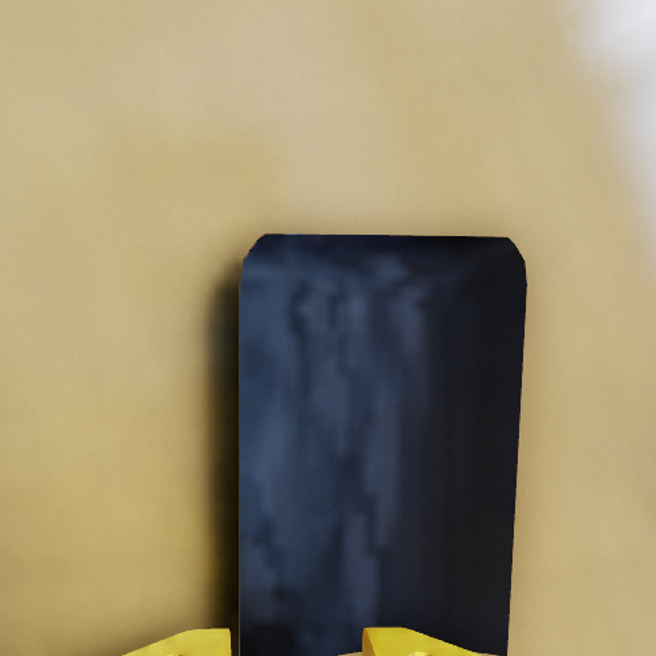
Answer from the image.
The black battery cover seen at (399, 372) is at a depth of 4 inches.
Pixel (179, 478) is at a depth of 4 inches.
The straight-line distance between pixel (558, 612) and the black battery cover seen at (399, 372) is 2 inches.
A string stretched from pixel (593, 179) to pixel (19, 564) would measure 4 inches.
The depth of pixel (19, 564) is 4 inches.
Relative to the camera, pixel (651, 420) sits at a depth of 4 inches.
